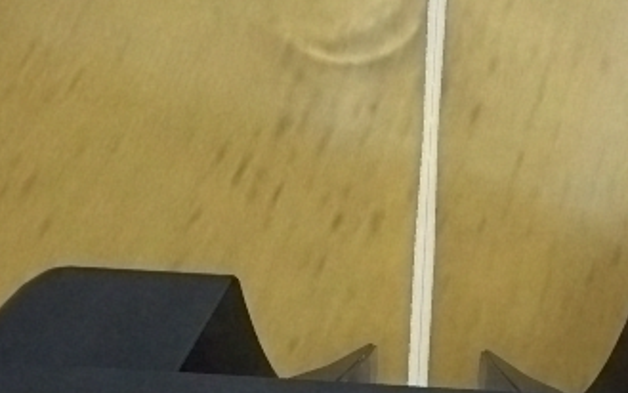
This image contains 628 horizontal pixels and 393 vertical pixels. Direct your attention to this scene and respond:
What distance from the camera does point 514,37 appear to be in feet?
0.574

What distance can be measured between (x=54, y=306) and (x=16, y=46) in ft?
0.636

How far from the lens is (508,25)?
17.5cm

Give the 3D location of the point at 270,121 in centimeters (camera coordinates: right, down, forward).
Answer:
(-1.3, -2.8, 19.4)

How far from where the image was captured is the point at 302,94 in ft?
0.629

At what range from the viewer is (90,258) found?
0.206 metres

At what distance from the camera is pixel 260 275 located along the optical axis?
0.193 m

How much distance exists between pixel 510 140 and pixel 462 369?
76 mm

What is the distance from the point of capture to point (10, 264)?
21.2cm

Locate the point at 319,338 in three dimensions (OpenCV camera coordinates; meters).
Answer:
(0.004, 0.045, 0.187)

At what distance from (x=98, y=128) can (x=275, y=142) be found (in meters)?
0.063

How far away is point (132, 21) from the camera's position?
207 millimetres

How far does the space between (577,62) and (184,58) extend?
14.1cm

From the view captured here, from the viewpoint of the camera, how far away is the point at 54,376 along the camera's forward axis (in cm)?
4.7

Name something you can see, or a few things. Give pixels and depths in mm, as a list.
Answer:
- long thin white strip [434,73]: 175 mm
